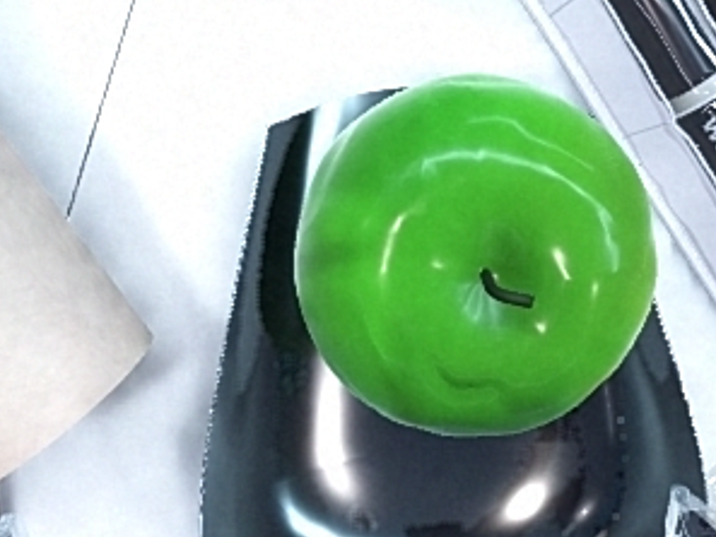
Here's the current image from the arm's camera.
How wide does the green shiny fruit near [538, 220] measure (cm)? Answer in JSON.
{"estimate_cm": 7.6}
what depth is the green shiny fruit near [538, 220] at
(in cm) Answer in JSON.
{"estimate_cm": 14.9}
